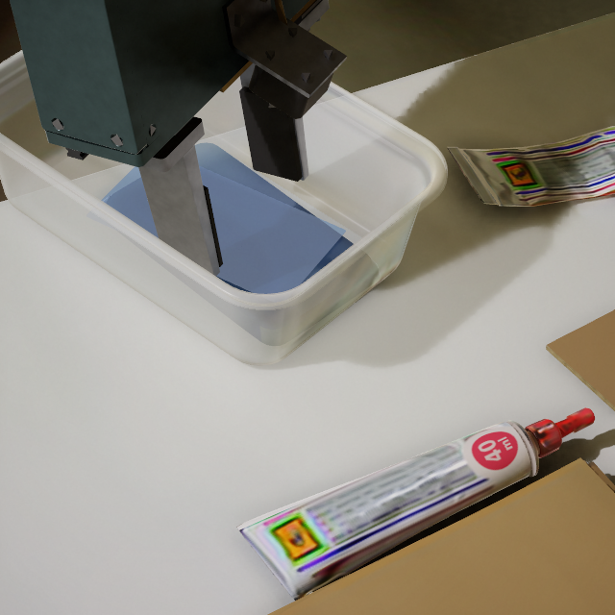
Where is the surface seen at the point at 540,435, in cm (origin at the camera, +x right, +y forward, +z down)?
(8.7, 80.3, 4.8)

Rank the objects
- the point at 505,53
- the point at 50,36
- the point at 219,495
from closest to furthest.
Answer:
the point at 50,36 < the point at 219,495 < the point at 505,53

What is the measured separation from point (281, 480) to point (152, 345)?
85 millimetres

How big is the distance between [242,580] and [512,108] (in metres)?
0.294

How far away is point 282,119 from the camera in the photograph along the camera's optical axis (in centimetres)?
87.1

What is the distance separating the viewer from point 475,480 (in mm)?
791

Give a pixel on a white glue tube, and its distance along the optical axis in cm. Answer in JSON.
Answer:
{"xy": [324, 533], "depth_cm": 77.8}

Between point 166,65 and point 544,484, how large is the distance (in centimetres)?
20.6

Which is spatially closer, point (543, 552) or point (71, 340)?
point (543, 552)

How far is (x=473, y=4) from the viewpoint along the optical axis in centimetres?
226.6

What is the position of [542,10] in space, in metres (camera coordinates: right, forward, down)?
(0.248, 2.265, -0.313)

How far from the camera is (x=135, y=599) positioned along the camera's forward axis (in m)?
0.765

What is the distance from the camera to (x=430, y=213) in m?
0.915

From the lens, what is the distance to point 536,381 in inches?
33.47

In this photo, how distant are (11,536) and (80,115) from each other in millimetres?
155

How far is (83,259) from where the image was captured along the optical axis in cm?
88.4

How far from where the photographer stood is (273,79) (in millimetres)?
801

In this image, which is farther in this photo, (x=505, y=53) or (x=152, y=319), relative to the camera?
(x=505, y=53)
